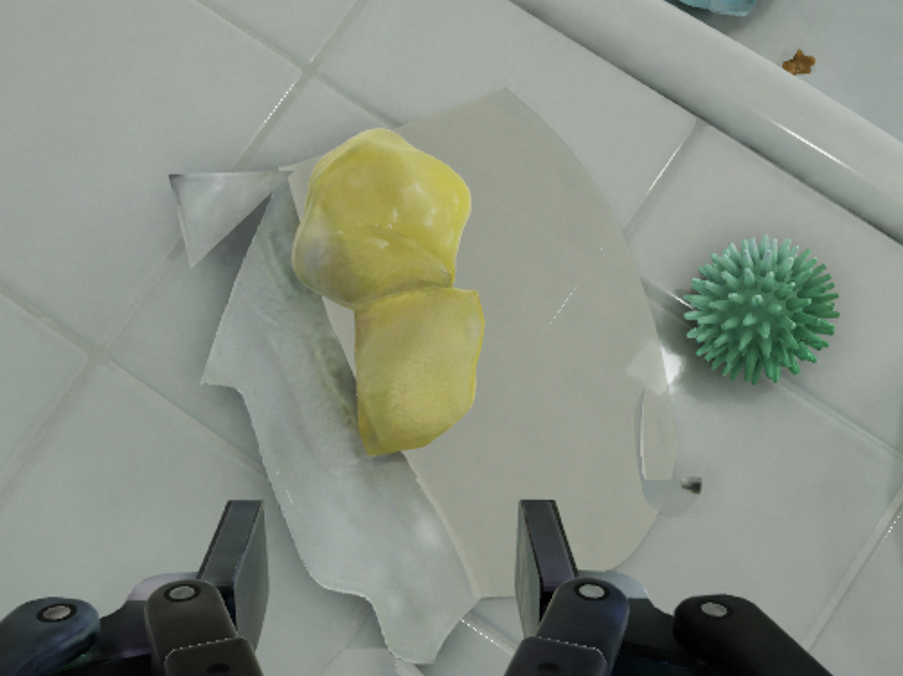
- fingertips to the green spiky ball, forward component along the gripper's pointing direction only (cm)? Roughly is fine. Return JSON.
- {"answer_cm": 8}
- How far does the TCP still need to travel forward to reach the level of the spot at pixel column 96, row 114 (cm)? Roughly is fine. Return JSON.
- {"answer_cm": 14}
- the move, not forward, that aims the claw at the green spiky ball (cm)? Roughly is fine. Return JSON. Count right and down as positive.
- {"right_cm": 9, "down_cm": -3}
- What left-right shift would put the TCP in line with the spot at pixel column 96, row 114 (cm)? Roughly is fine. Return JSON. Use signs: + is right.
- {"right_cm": -10}
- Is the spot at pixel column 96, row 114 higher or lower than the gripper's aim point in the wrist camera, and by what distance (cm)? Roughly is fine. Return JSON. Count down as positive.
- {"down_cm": -8}
